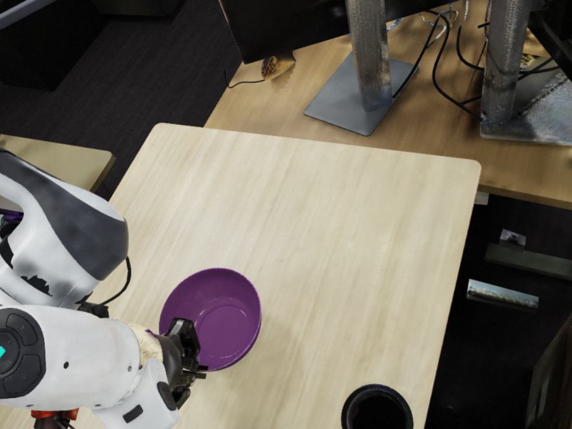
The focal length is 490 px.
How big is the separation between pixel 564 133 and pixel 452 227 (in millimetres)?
338

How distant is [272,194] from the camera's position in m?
0.897

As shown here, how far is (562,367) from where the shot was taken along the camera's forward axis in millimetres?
1020

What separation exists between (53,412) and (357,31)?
0.794 meters

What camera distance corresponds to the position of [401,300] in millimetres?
732

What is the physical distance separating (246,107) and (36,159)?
55.0 cm

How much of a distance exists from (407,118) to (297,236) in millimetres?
432

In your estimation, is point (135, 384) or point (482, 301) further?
point (482, 301)

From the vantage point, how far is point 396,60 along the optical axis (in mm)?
1180

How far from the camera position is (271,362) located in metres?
0.730

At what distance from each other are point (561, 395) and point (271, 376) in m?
0.626

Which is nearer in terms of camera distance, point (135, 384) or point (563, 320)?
point (135, 384)

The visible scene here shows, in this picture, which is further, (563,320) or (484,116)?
(563,320)

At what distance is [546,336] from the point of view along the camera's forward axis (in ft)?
4.777

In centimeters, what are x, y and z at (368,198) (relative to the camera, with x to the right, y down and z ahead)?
(14.1, -2.7, 84.1)

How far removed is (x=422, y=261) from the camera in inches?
29.78

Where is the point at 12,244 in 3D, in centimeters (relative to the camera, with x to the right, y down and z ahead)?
(-25.5, 2.8, 44.9)

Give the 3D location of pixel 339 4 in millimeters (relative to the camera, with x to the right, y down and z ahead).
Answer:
(107, -423, 987)

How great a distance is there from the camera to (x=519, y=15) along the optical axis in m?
0.768

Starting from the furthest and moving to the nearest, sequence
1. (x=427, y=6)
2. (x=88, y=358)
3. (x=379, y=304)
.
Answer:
1. (x=427, y=6)
2. (x=379, y=304)
3. (x=88, y=358)

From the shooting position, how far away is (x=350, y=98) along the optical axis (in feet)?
3.758

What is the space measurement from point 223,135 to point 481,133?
0.513 meters

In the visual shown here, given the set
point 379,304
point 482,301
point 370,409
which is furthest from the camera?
point 370,409
